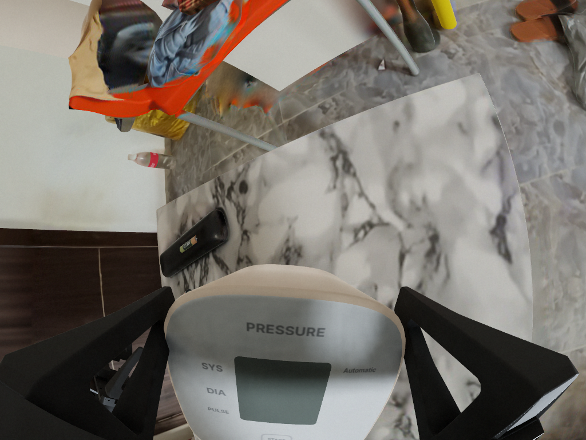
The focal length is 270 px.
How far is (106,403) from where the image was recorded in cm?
22.9

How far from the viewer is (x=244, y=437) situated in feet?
0.39

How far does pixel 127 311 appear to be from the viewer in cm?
7.4

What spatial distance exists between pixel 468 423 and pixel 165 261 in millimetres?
394

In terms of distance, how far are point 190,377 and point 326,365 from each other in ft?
0.20

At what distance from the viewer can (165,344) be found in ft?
0.31

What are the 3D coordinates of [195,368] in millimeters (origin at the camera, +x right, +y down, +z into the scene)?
(-42, 64, 99)

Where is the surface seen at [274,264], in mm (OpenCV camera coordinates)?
(-11, 26, 155)

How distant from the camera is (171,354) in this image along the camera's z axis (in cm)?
9.7

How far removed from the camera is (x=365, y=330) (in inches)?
3.55

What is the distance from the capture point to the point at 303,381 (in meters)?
0.10

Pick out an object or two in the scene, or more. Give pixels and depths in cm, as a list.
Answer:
- black elongated slab [203, 240]: 30.1 cm
- blood pressure monitor [259, 331]: 9.1 cm

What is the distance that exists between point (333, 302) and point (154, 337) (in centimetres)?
7.2

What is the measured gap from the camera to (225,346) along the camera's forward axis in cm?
9.4

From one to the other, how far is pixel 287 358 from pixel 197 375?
0.04 meters

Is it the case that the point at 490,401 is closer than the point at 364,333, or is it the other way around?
the point at 490,401

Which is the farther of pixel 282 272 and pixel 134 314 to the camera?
pixel 282 272

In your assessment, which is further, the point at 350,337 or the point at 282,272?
the point at 282,272
